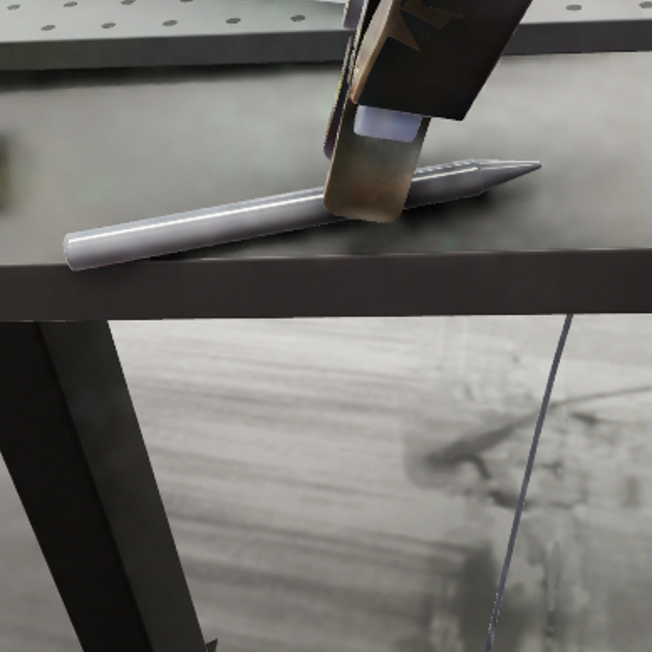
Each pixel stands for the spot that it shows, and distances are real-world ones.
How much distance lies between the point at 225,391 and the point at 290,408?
0.100 meters

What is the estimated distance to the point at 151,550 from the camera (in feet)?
2.895

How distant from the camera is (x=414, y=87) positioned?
225 millimetres

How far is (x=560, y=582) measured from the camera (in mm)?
1083

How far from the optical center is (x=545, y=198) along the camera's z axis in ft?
0.977

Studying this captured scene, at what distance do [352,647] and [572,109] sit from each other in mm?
814

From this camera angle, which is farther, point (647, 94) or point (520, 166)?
point (647, 94)

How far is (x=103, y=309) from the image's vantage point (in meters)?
0.313

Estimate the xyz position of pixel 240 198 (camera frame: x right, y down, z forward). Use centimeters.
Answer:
(-2.7, -4.0, 32.3)

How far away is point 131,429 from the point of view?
0.833m

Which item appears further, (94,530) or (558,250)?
(94,530)

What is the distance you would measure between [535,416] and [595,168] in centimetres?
99.9

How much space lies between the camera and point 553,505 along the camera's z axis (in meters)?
1.164

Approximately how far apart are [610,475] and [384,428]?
0.278m

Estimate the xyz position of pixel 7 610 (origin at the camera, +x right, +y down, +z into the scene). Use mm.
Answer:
(-348, 311, 1138)

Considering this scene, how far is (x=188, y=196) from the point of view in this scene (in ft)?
1.077

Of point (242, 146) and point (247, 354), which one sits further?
point (247, 354)
